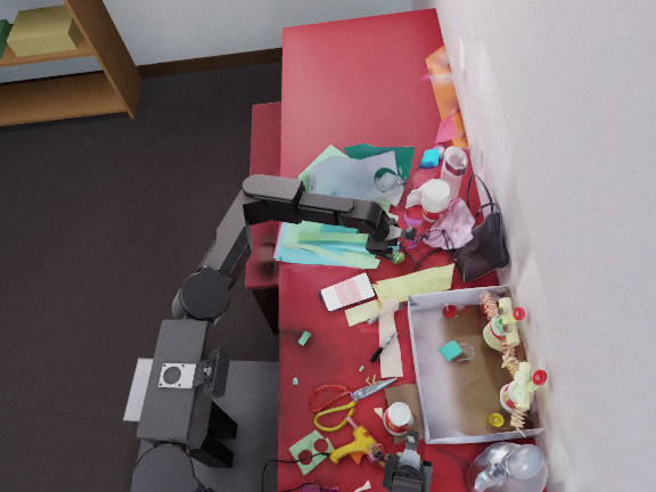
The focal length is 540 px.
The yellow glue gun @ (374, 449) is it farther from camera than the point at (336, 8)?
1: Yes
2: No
2
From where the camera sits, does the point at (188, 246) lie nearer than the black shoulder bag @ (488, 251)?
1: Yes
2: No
2
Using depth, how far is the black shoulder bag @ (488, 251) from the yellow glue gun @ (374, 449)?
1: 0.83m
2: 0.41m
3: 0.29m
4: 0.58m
4
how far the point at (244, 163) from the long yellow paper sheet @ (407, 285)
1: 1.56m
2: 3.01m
1
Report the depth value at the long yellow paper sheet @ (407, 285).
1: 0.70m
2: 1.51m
2
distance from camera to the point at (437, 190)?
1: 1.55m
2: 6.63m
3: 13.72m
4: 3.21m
1
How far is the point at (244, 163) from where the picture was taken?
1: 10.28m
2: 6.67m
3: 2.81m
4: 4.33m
3
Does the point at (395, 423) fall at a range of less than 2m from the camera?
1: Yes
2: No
1
